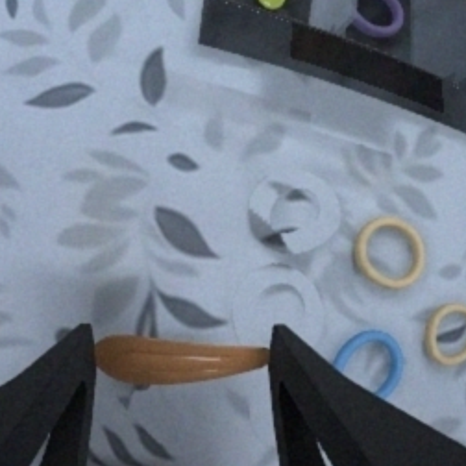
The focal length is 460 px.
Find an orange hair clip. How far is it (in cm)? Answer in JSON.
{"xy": [135, 361], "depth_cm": 11.1}
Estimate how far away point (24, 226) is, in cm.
19.5
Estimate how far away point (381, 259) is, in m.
0.223
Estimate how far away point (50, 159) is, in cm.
20.1
